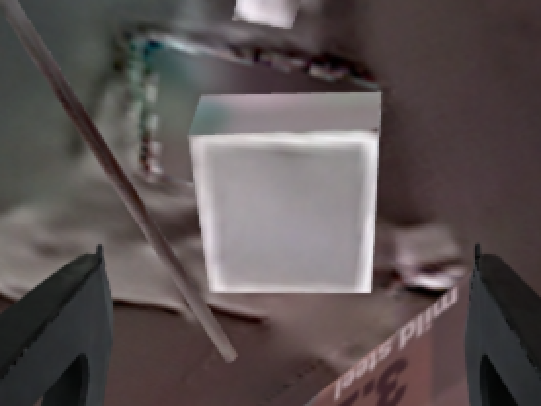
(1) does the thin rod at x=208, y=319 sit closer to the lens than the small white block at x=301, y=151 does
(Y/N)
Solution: N.
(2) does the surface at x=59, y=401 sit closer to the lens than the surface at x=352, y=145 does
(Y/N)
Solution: Y.
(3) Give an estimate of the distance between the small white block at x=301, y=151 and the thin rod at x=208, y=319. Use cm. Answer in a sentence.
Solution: The 3D distance between the small white block at x=301, y=151 and the thin rod at x=208, y=319 comes to 6.8 centimeters.
